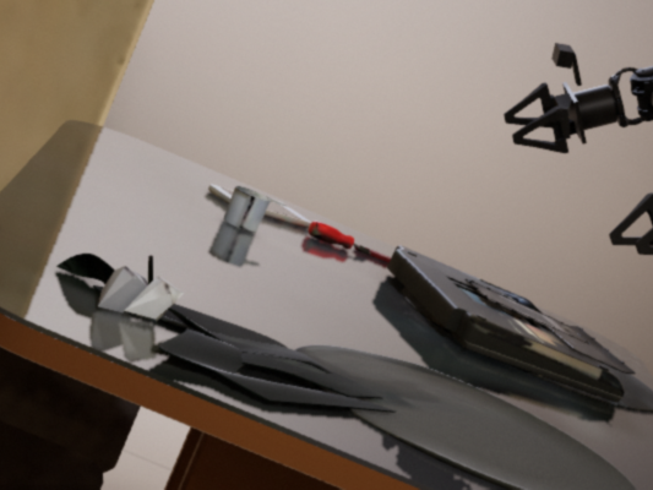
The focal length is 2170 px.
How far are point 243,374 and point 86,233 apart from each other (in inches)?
15.65

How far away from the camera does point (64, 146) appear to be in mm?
2857

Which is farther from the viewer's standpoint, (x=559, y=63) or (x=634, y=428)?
(x=559, y=63)

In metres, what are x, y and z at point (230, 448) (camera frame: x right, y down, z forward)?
(-0.100, 0.213, 2.268)

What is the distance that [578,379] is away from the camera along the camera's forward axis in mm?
2671

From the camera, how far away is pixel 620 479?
2273 mm

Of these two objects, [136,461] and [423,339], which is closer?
[423,339]

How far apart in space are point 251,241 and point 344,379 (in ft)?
1.985

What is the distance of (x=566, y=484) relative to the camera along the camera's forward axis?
2.157 m

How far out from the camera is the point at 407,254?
9.458 feet

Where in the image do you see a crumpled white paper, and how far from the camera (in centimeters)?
(140, 301), 208.2 centimeters

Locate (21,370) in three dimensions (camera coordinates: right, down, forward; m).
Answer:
(-0.401, 0.165, 2.855)

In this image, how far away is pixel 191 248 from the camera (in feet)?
8.360

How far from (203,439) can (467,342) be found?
1.549ft

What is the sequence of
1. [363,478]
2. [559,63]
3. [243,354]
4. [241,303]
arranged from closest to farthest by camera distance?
[363,478]
[243,354]
[241,303]
[559,63]

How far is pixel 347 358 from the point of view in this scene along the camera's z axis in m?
2.302

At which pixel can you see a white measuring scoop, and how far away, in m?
(244, 217), 2.793 m

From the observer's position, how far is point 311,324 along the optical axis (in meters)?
2.412

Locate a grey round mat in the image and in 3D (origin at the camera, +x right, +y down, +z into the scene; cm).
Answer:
(645, 397), at (41.4, 19.8, 282.1)

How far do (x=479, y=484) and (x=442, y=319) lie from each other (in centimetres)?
65.5

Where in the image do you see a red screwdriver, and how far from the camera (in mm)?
(335,237), 2971 mm
